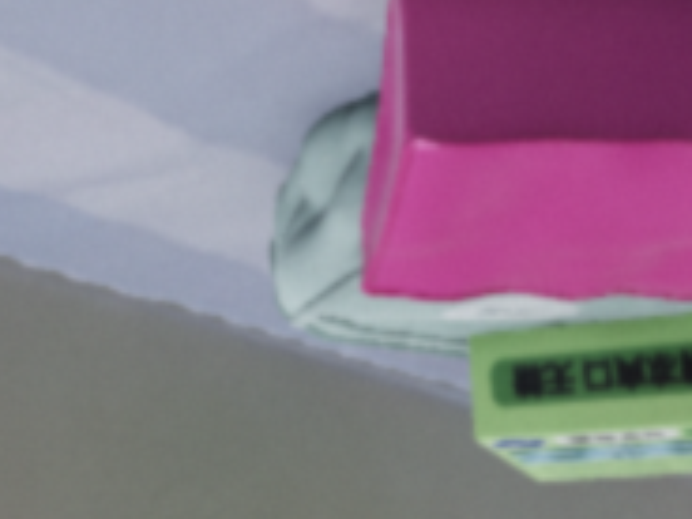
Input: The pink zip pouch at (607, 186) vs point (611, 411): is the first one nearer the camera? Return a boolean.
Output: True
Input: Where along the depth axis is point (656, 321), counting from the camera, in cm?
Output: About 28.8 cm
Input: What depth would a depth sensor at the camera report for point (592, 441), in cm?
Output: About 29.9 cm
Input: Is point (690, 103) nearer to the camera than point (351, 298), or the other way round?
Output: Point (690, 103)
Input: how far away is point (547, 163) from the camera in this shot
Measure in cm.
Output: About 19.3 cm
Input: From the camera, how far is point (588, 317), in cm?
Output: About 29.3 cm
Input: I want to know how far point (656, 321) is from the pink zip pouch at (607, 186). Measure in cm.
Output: About 9.8 cm
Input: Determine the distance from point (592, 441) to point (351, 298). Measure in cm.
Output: About 7.2 cm
